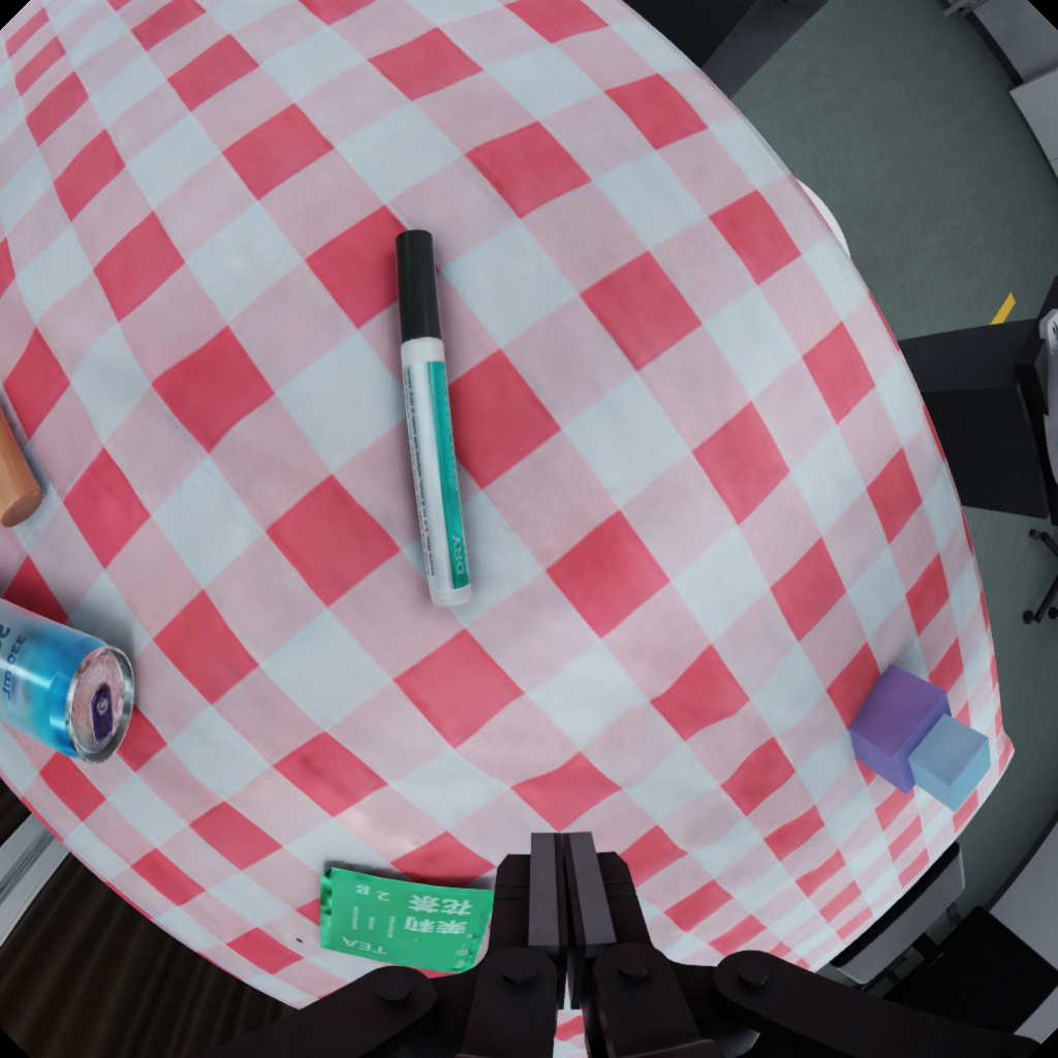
the white marker at <437, 446> breadth - 1.6 cm
real length of the white marker at <437, 446> - 9.9 cm
distance camera to the light blue cube at <939, 768> - 18.2 cm
